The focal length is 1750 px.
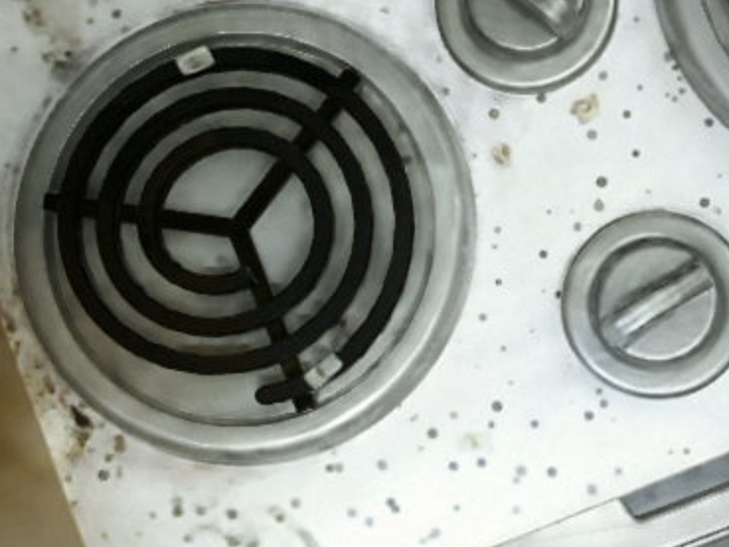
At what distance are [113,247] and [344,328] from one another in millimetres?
70

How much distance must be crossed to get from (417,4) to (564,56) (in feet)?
0.152

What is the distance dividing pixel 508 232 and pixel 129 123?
0.115 m

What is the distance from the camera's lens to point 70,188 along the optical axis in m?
0.499

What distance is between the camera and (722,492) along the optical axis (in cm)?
62.0

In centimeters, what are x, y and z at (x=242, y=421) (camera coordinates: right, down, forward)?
(-3.5, 4.2, 50.0)

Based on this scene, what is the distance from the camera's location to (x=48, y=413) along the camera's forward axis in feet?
1.685

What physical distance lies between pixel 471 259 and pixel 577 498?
0.074m

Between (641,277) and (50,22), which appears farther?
(50,22)

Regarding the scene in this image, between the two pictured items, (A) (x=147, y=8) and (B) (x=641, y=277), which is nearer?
(B) (x=641, y=277)

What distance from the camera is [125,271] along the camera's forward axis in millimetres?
496

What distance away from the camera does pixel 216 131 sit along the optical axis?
0.496m

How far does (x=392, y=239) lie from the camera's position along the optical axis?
19.72 inches

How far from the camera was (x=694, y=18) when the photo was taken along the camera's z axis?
492 millimetres

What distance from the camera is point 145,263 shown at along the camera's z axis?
19.98 inches

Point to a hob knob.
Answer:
[674,311]

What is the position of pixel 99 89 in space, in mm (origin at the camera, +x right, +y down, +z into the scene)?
(-77, -53, 507)
